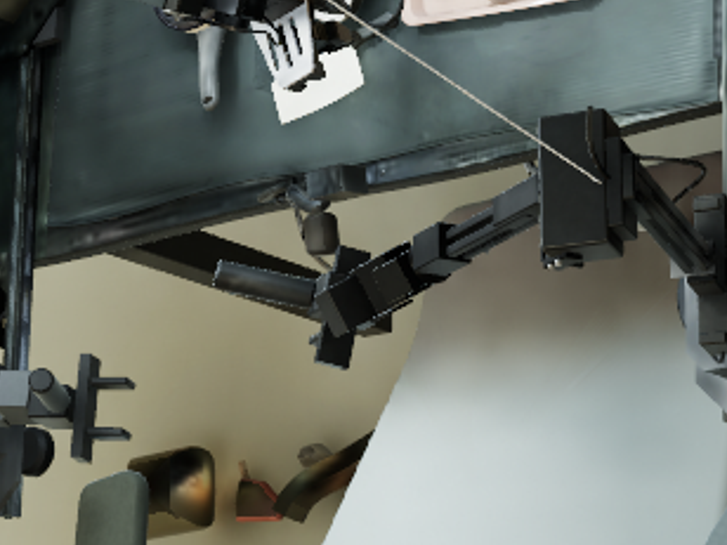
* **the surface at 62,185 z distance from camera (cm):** 256
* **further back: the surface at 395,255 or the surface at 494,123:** surface at 494,123
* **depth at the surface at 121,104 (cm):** 252
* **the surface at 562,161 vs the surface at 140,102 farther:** surface at 140,102
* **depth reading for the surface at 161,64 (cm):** 250
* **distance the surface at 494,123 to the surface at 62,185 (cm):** 56
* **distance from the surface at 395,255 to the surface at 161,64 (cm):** 71
